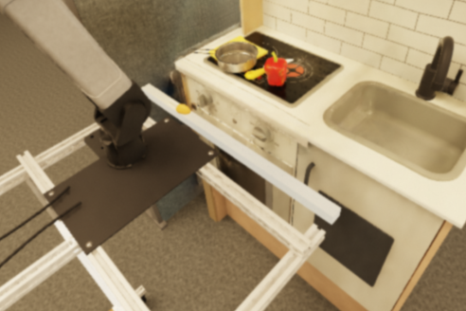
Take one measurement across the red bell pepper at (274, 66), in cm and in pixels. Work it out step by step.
Real size ≈ 6.2 cm
Edges: (273, 85), (276, 56)
Apparent size = √((276 - 273)² + (85 - 56)²) = 29 px
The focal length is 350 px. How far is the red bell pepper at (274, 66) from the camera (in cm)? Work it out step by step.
Depth = focal length · real size / apparent size = 350 · 6.2 / 29 = 74.8 cm
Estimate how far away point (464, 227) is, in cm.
120.8
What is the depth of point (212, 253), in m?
1.195
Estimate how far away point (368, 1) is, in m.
0.716
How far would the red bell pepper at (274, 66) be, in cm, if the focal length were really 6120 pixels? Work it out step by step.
Depth = focal length · real size / apparent size = 6120 · 6.2 / 29 = 1308.4 cm
